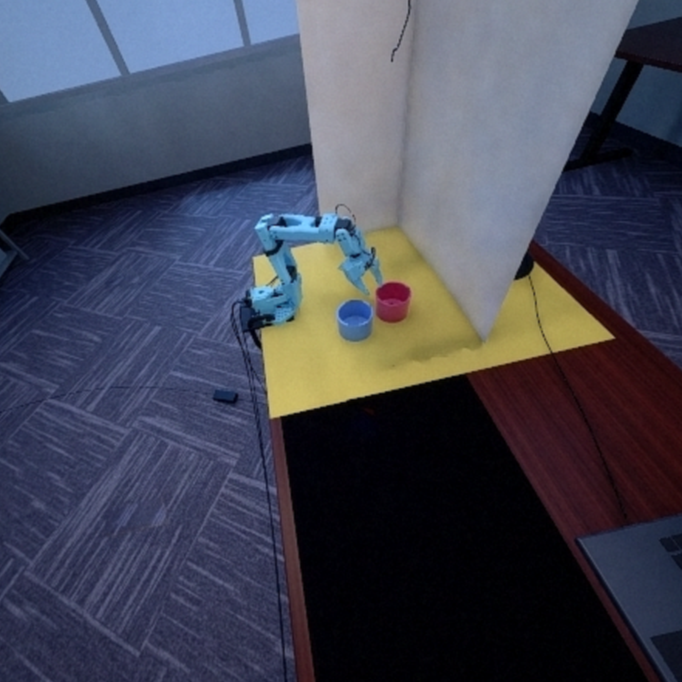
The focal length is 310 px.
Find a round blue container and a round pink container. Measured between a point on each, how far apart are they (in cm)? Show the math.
Round blue container: at (356, 319), depth: about 75.5 cm
Round pink container: at (388, 314), depth: about 71.7 cm
Difference in the image plane: about 6.9 cm
Depth difference = 75.5 - 71.7 = 3.8 cm
Distance = sqrt(difference in the image plane^2 + depth difference^2) = sqrt(6.9^2 + 3.8^2) = 7.9 cm
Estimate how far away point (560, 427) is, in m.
0.541
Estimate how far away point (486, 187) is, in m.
0.551
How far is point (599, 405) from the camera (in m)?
0.553
